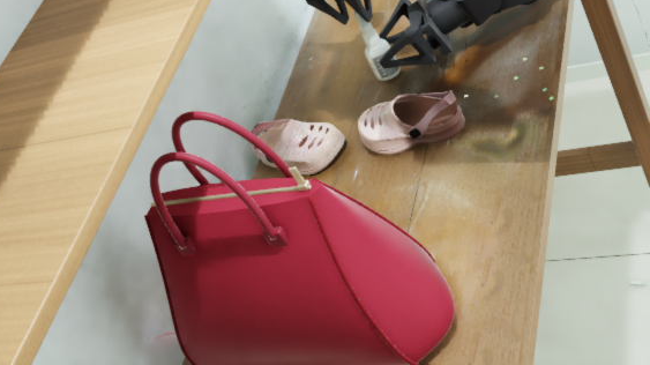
Q1. Could you tell me how far apart the pink foam clog at x=397, y=120 and the red handbag at x=372, y=306 really are (m)? A rough figure will do. Leave out the unit.
A1. 0.4

Q2. How far does the camera sit from the red handbag (m)? A rough figure will do. Leave out the unit.
A2. 1.1

Q3. 0.1 metres: is the pink foam clog at x=397, y=120 wider than that?
A3. No

